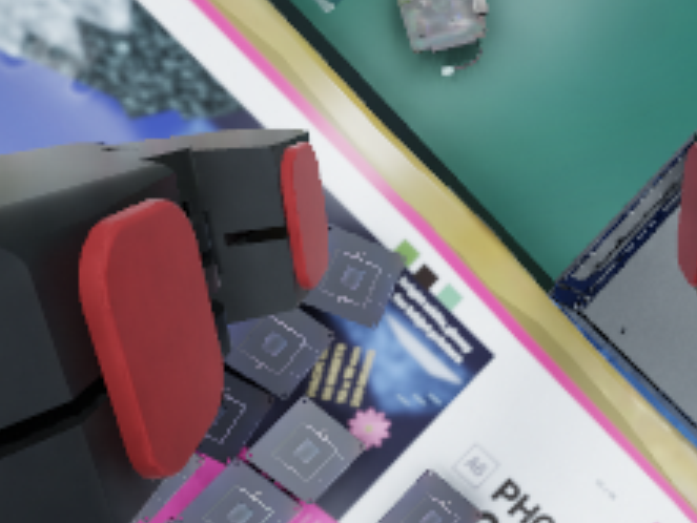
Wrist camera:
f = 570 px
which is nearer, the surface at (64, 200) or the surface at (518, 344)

surface at (64, 200)

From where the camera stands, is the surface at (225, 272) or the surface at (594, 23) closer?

surface at (225, 272)

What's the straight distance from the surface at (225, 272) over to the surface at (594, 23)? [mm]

254

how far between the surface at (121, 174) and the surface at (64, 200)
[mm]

14

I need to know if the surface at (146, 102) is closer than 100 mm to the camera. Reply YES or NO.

NO

